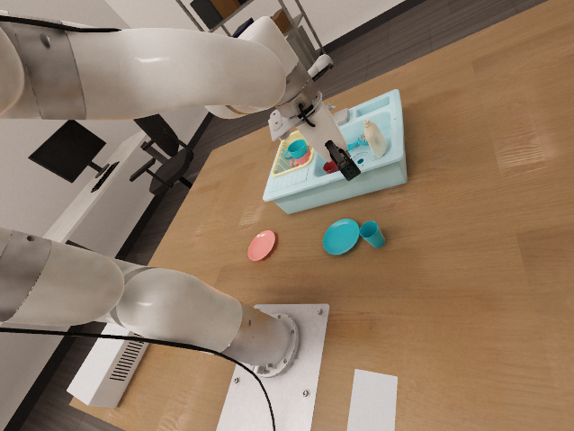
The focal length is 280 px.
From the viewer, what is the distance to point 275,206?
2.958 feet

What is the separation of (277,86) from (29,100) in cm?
23.7

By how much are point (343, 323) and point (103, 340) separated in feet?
2.509

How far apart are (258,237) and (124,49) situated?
1.971 feet

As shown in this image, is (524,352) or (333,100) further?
(333,100)

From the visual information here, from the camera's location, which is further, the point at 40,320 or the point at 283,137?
the point at 283,137

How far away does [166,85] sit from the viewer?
0.309 m

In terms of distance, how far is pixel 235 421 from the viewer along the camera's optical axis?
56.0cm

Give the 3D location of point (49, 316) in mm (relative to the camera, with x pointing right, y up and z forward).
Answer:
(-239, -105, 329)

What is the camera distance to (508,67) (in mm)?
624

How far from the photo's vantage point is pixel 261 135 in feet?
4.261

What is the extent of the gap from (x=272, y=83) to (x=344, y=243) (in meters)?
0.399

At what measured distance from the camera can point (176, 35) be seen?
0.301 meters

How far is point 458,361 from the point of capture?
0.377 m

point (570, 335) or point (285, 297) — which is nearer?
point (570, 335)

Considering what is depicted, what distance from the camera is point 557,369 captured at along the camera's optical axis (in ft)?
0.999

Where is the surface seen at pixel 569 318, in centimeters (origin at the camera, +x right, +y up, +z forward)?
(39.1, -14.0, 32.0)
